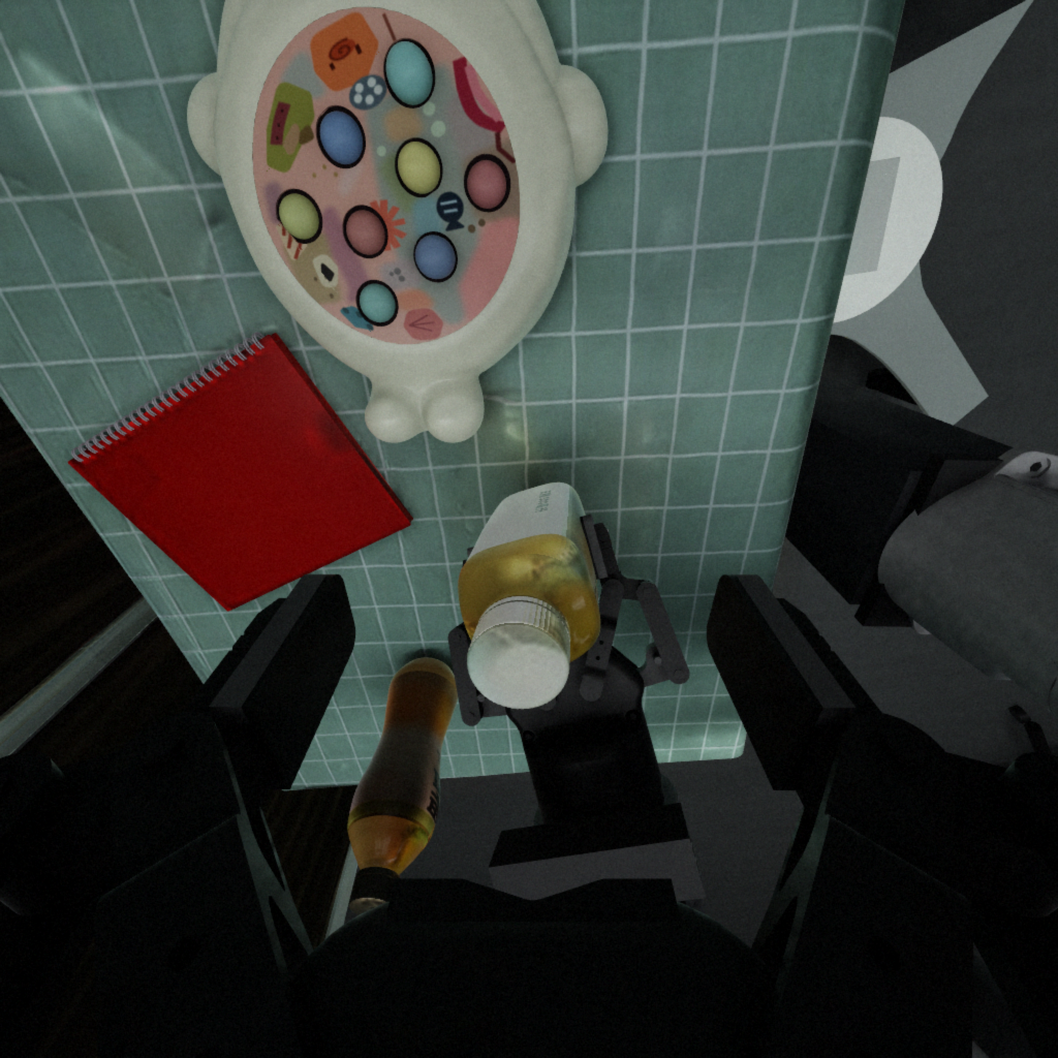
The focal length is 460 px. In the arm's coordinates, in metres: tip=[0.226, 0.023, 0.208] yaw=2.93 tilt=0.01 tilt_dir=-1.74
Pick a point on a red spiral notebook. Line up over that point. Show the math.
Red spiral notebook: pixel (286, 507)
Going straight down, the gripper lands at: (529, 374)
Offset right in the picture ≈ -0.202 m
Offset up in the picture ≈ -0.104 m
Picture right, in the arm's axes = (cos(yaw), sin(yaw)) = (cos(2.93), sin(2.93)) = (-0.978, 0.210)
Picture up, in the arm's axes = (-sin(yaw), cos(yaw)) = (-0.210, -0.978)
Move = offset right × picture right + offset up × picture up = -0.202 × (-0.978, 0.210) + (-0.104) × (-0.210, -0.978) = (0.219, 0.059) m
Target = tip + move = (0.226, 0.023) + (0.219, 0.059) = (0.445, 0.082) m
Length of the move = √(0.219² + 0.059²) = 0.227 m
Lined up to begin with (within 0.02 m)? 0.227 ≥ 0.02, so no
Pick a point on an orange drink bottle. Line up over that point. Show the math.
Orange drink bottle: pixel (387, 796)
Going straight down, the gripper lands at: (529, 374)
Offset right in the picture ≈ -0.106 m
Offset up in the picture ≈ -0.272 m
Picture right, in the arm's axes = (cos(yaw), sin(yaw)) = (cos(2.93), sin(2.93)) = (-0.978, 0.210)
Picture up, in the arm's axes = (-sin(yaw), cos(yaw)) = (-0.210, -0.978)
Move = offset right × picture right + offset up × picture up = -0.106 × (-0.978, 0.210) + (-0.272) × (-0.210, -0.978) = (0.161, 0.244) m
Target = tip + move = (0.226, 0.023) + (0.161, 0.244) = (0.387, 0.267) m
Length of the move = √(0.161² + 0.244²) = 0.292 m
Lined up to begin with (within 0.02 m)? 0.292 ≥ 0.02, so no
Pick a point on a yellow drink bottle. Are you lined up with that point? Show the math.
Yellow drink bottle: pixel (535, 554)
Going straight down, the gripper lands at: (529, 374)
Offset right in the picture ≈ 0.002 m
Offset up in the picture ≈ -0.044 m
Picture right, in the arm's axes = (cos(yaw), sin(yaw)) = (cos(2.93), sin(2.93)) = (-0.978, 0.210)
Picture up, in the arm's axes = (-sin(yaw), cos(yaw)) = (-0.210, -0.978)
Move = offset right × picture right + offset up × picture up = 0.002 × (-0.978, 0.210) + (-0.044) × (-0.210, -0.978) = (0.007, 0.043) m
Target = tip + move = (0.226, 0.023) + (0.007, 0.043) = (0.233, 0.066) m
Length of the move = √(0.007² + 0.043²) = 0.044 m
Lined up (within 0.02 m)? 0.044 ≥ 0.02, so no
